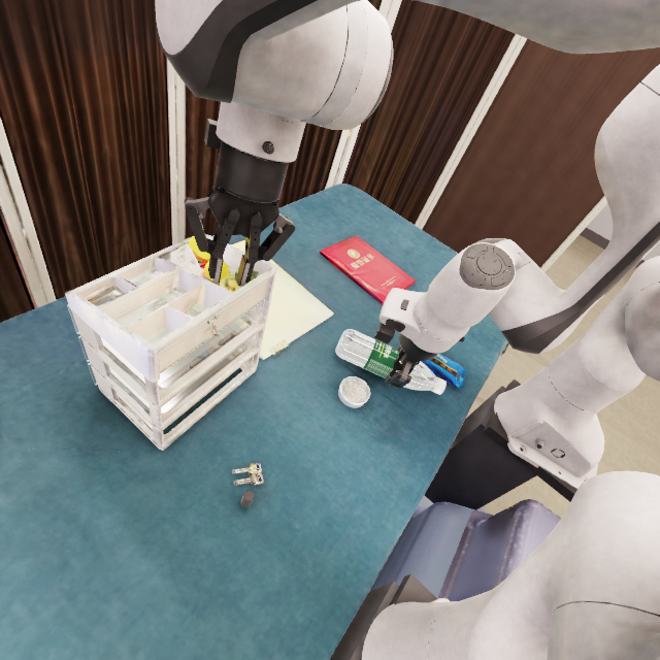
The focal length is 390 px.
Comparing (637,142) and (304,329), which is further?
(304,329)

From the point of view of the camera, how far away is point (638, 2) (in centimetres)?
14.5

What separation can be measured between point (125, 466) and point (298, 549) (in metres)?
0.268

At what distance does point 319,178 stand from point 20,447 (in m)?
1.082

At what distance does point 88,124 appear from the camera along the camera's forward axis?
2.763ft

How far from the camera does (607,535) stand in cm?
26.5

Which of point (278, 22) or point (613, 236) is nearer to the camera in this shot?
point (278, 22)

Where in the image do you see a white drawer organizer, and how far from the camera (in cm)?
(154,382), 44.7 cm

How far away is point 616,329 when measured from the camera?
63.2cm

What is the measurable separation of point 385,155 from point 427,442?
3.274ft

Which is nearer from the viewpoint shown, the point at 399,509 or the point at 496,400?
the point at 399,509

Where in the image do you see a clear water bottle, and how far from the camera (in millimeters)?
(358, 354), 753 millimeters

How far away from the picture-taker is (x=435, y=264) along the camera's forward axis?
1131 millimetres

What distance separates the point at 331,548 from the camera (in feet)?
1.832

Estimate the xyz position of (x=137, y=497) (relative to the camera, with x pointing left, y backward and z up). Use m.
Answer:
(0.260, -0.529, -0.226)

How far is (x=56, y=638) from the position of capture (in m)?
0.420

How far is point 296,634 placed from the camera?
483mm

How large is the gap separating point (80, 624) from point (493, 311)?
63.8cm

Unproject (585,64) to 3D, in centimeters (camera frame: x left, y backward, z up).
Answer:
(-75.7, -116.3, 78.8)

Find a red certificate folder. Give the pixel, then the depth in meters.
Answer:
(385,275), 1.007 meters
